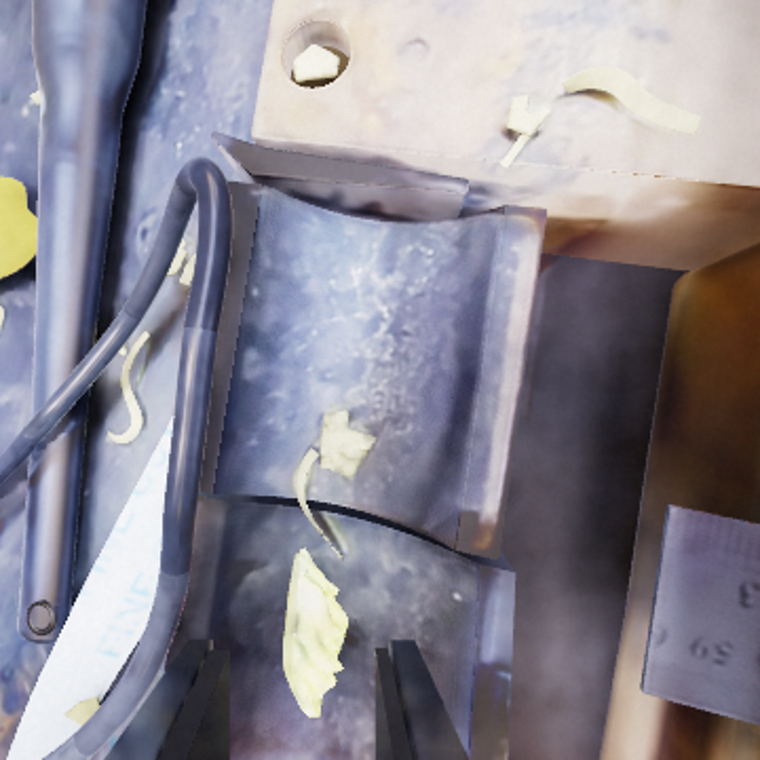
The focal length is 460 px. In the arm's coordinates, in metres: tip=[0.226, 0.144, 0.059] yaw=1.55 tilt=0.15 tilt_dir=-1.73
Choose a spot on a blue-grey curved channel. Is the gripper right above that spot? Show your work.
Blue-grey curved channel: pixel (319, 286)
Where the gripper would land: (308, 692)
Error right in the picture: about 0.000 m
Error up in the picture: about 0.073 m
Picture right, in the arm's axes = (cos(yaw), sin(yaw)) = (cos(1.55), sin(1.55)) = (0.021, 1.000)
Picture up, in the arm's axes = (-sin(yaw), cos(yaw)) = (-1.000, 0.021)
Move = error right * picture right + error up * picture up = 0.000 * (0.021, 1.000) + 0.073 * (-1.000, 0.021) = (-0.073, 0.002) m
Target = tip + move = (0.226, 0.144) + (-0.073, 0.002) = (0.153, 0.146) m
Length of the move = sqrt((-0.073)^2 + 0.002^2) = 0.073 m
Lined up (within 0.02 m)? 0.073 >= 0.02, so no
